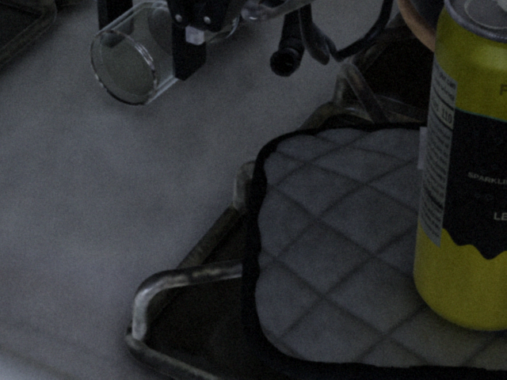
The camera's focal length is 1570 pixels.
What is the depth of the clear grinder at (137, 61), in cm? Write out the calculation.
Real size ≈ 4.9 cm
Endpoints: (122, 14), (150, 102)
Size in the image = √((150 − 122)² + (102 − 14)²) = 92 px
Distance from the camera = focal length × real size / size in the image = 1570 × 4.9 / 92 = 83.6 cm
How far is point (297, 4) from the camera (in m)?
0.632
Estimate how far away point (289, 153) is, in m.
0.741
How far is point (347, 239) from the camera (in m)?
0.685
